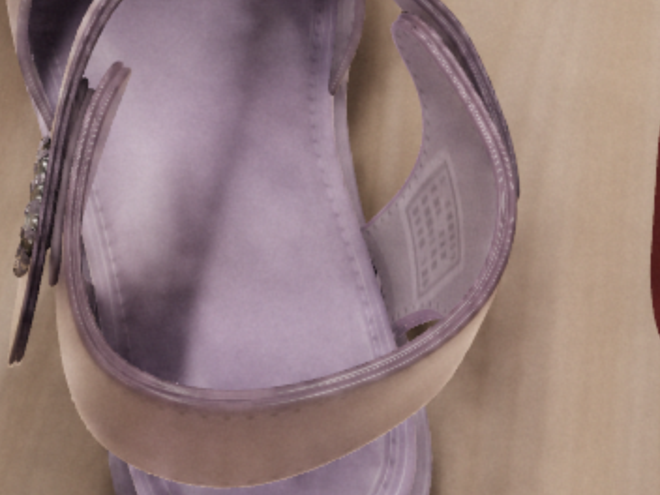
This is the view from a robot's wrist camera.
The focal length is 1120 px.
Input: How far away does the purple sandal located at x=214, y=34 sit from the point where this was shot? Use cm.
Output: Somewhere near 21.7 cm.
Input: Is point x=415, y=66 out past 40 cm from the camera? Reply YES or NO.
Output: NO
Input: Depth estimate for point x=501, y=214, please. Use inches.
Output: Somewhere near 6.0 in.
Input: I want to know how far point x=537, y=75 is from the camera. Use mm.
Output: It's about 233 mm away.
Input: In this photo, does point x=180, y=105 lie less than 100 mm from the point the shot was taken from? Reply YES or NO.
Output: NO
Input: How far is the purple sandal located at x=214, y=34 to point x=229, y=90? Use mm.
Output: ~13 mm
